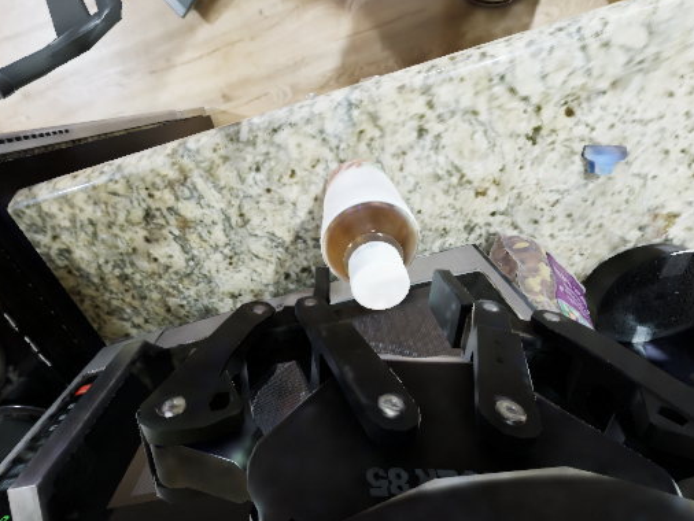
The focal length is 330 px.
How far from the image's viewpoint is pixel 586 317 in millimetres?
332

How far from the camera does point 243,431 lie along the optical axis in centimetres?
7.3

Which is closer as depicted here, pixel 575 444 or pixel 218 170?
pixel 575 444

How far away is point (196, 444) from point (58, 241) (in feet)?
1.432

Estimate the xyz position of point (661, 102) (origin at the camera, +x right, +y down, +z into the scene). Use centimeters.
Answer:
(28.5, -14.5, 33.8)

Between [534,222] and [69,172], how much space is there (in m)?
0.624

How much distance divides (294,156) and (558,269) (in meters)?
0.286

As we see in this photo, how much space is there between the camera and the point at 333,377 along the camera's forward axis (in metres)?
0.087

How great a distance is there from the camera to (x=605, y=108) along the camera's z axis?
0.337 m

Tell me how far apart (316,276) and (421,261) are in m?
0.226

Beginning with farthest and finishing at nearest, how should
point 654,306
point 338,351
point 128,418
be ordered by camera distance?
point 654,306
point 128,418
point 338,351

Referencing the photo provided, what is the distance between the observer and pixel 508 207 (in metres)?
0.376

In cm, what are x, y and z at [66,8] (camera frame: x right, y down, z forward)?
(-9.6, -8.6, 10.7)

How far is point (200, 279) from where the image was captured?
0.397 metres

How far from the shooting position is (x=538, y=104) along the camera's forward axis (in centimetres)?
33.2

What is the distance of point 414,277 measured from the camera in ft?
1.089

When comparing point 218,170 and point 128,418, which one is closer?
point 128,418
